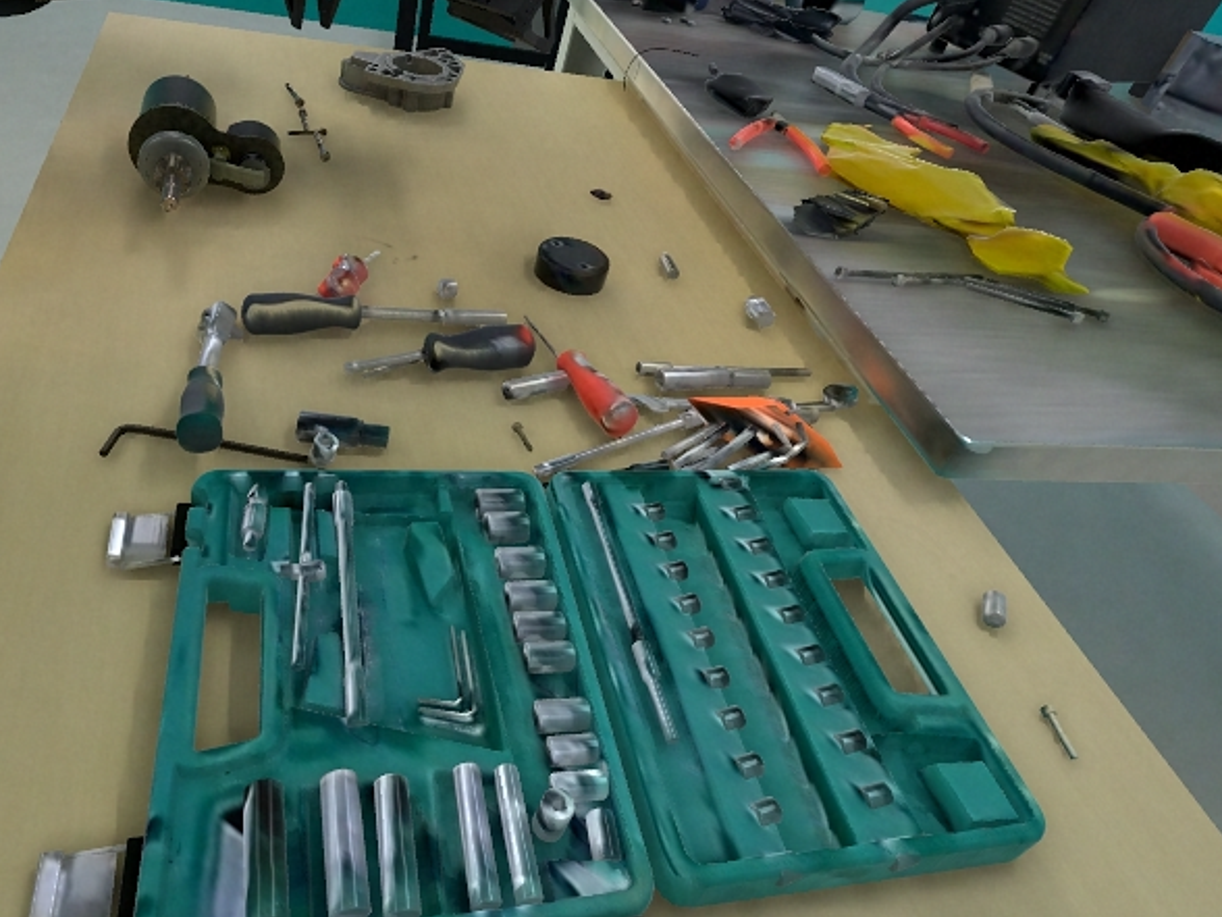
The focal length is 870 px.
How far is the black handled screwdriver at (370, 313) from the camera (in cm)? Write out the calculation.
Actual size: about 18.8 cm
Edge pixels: (241, 313), (507, 313)
Size in the image = 507 - 241 = 266 px
Distance = focal length * actual size / size in the image = 870 * 18.8 / 266 = 61.5 cm
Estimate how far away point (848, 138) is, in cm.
98.1
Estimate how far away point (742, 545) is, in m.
0.494
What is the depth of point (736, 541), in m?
0.495
